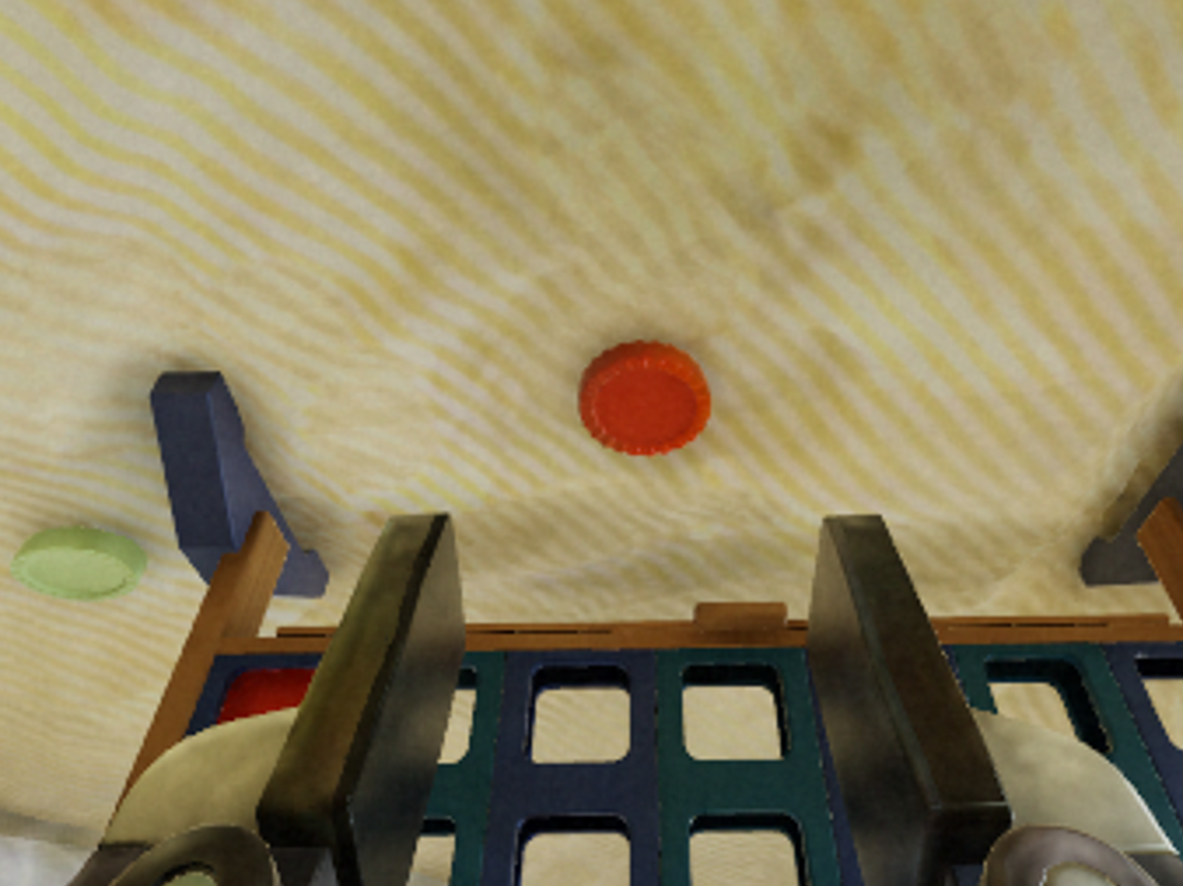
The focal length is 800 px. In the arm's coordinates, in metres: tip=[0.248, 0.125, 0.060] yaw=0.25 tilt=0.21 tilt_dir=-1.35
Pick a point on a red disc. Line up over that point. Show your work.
Red disc: pixel (628, 390)
Spot straight below the gripper: (640, 232)
Error right in the image ≈ -0.002 m
Error up in the image ≈ -0.042 m
Image right, in the arm's axes = (cos(yaw), sin(yaw)) = (cos(0.25), sin(0.25)) = (0.969, 0.247)
Image up, in the arm's axes = (-sin(yaw), cos(yaw)) = (-0.247, 0.969)
Move = error right × image right + error up × image up = -0.002 × (0.969, 0.247) + (-0.042) × (-0.247, 0.969) = (0.008, -0.041) m
New position = tip + move = (0.248, 0.125) + (0.008, -0.041) = (0.256, 0.084) m
Length of the move = √(0.008² + (-0.041)²) = 0.042 m
Lined up before moving (within 0.02 m)? 0.042 ≥ 0.02, so no
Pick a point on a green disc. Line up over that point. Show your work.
Green disc: pixel (68, 548)
Spot straight below the gripper: (640, 232)
Error right in the image ≈ -0.153 m
Error up in the image ≈ -0.091 m
Image right, in the arm's axes = (cos(yaw), sin(yaw)) = (cos(0.25), sin(0.25)) = (0.969, 0.247)
Image up, in the arm's axes = (-sin(yaw), cos(yaw)) = (-0.247, 0.969)
Move = error right × image right + error up × image up = -0.153 × (0.969, 0.247) + (-0.091) × (-0.247, 0.969) = (-0.126, -0.126) m
New position = tip + move = (0.248, 0.125) + (-0.126, -0.126) = (0.122, -0.001) m
Length of the move = √((-0.126)² + (-0.126)²) = 0.178 m
Lined up before moving (within 0.02 m)? 0.178 ≥ 0.02, so no
